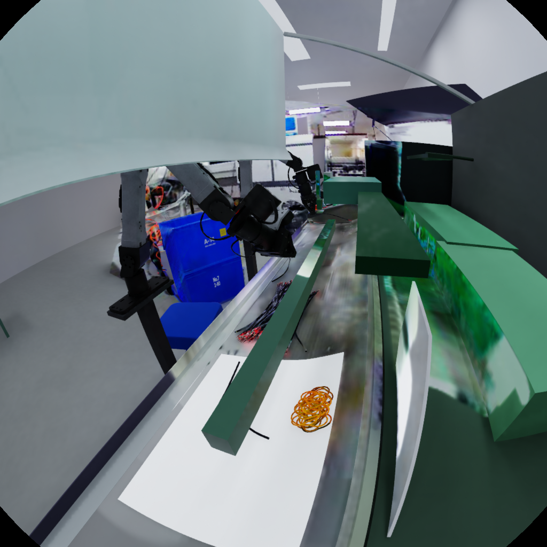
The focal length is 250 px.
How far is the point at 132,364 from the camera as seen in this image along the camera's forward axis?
136.9 centimetres

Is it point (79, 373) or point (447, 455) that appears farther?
point (79, 373)

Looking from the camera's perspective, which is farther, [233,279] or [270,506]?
[233,279]

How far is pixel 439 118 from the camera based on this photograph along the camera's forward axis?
4.000ft

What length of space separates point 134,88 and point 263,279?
547mm

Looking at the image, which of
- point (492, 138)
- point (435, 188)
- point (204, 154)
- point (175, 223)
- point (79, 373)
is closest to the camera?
point (204, 154)

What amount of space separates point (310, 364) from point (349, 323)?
0.353 ft

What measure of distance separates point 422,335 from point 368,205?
268 millimetres

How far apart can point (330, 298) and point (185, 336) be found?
2.047ft

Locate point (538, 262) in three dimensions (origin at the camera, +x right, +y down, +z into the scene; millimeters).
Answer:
(575, -24, 313)

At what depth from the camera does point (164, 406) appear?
30.8 centimetres

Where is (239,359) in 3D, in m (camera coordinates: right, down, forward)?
(-0.057, 0.146, 0.399)

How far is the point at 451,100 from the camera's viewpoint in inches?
44.17

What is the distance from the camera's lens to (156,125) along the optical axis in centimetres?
27.8

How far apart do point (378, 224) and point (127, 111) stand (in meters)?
0.338

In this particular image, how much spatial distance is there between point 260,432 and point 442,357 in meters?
0.258

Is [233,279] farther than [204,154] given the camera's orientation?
Yes

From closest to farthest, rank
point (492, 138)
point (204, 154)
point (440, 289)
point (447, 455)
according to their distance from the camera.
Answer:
point (447, 455), point (204, 154), point (440, 289), point (492, 138)

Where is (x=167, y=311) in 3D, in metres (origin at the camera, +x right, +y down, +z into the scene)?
(-0.494, 0.179, 1.078)

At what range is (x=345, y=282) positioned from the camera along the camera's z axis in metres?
0.574

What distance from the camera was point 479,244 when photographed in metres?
0.398

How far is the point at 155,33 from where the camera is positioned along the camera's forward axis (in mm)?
205

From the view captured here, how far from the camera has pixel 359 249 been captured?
19.3cm
